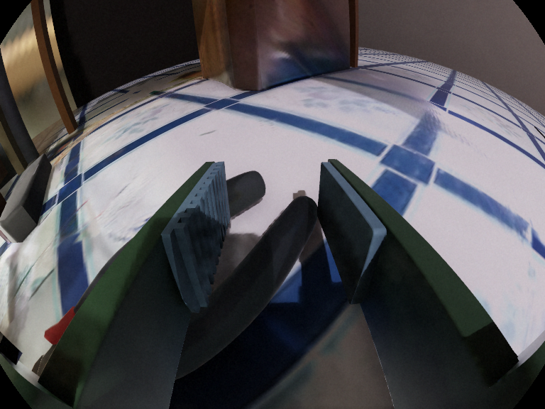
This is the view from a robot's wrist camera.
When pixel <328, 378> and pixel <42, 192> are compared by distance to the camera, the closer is pixel <328, 378>.
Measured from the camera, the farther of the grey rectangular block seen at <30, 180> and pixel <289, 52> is pixel <289, 52>.
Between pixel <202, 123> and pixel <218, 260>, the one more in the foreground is pixel <218, 260>.
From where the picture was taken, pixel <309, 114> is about 201mm away.
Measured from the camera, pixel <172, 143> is 184mm away.
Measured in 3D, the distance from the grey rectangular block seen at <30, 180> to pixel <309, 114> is 313mm.
